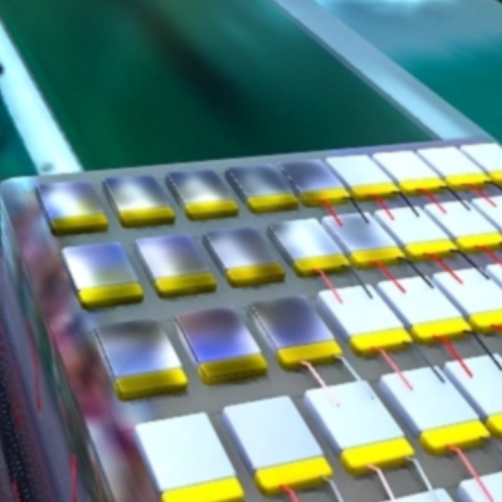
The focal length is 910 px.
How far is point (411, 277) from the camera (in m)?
0.31
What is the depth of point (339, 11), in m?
1.33
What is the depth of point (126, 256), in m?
0.29
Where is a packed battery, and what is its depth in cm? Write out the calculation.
Position in the image: (136, 191)
Edges: (109, 204), (167, 198)
Apparent span = √((167 − 109)² + (204 − 198)²) = 58 px
Real span ≈ 2.1 cm
Distance = focal length × real span ÷ apparent span = 910 × 2.1 ÷ 58 = 32.9 cm
